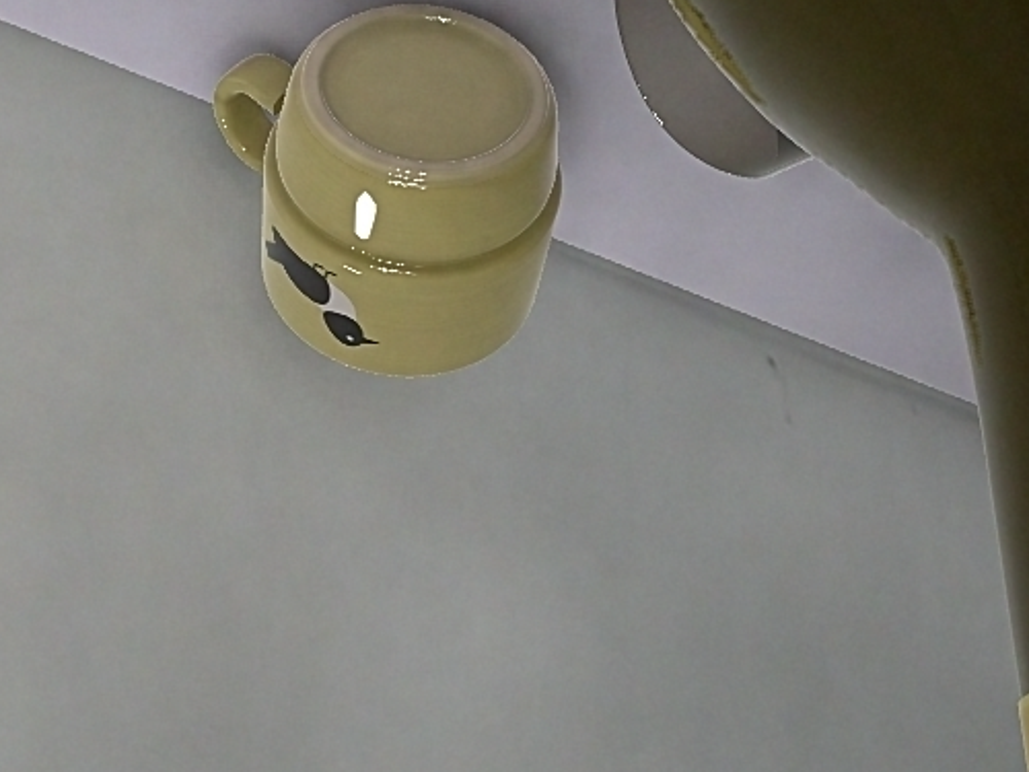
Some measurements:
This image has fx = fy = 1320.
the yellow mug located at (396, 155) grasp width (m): 0.09
